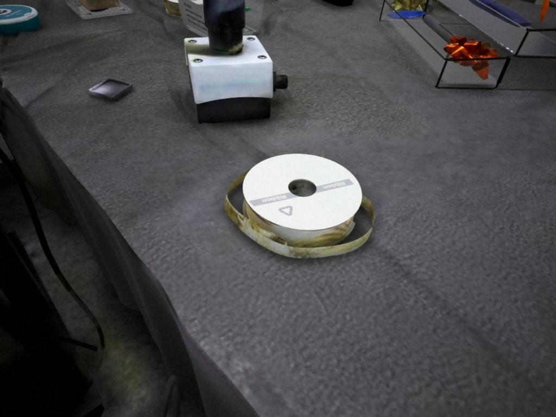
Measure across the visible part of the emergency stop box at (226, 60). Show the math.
Physical size ~ 7.4 cm
Edge pixels: (186, 64), (269, 56)
Size in pixels = sqrt((269 - 186)**2 + (64 - 56)**2) = 83 px
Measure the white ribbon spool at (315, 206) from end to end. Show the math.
Physical size ~ 10.7 cm
Edge pixels: (224, 206), (373, 206)
Size in pixels = 373 - 224 = 149 px
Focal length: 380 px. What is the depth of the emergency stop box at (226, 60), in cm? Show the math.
Distance from the camera = focal length * physical size / size in pixels = 380 * 7.4 / 83 = 33.9 cm
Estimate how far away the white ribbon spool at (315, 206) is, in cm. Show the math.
Distance from the camera = focal length * physical size / size in pixels = 380 * 10.7 / 149 = 27.3 cm
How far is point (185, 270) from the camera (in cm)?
23.0
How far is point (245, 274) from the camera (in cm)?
23.0
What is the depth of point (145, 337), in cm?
96.1
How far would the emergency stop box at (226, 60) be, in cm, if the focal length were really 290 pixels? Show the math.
Distance from the camera = focal length * physical size / size in pixels = 290 * 7.4 / 83 = 25.9 cm
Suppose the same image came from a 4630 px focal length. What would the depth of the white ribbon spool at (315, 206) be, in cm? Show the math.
Distance from the camera = focal length * physical size / size in pixels = 4630 * 10.7 / 149 = 332.5 cm
